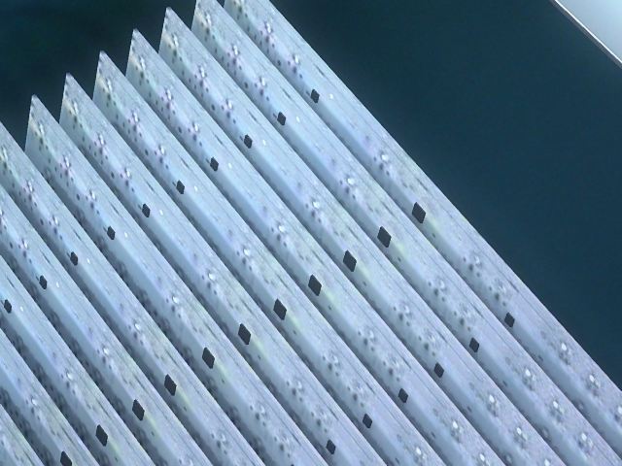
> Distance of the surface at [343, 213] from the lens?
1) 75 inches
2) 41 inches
2)
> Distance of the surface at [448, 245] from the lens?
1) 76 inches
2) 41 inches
2)
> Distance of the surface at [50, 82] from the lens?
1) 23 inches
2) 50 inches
2)
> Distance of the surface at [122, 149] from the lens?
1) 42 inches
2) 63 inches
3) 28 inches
1)
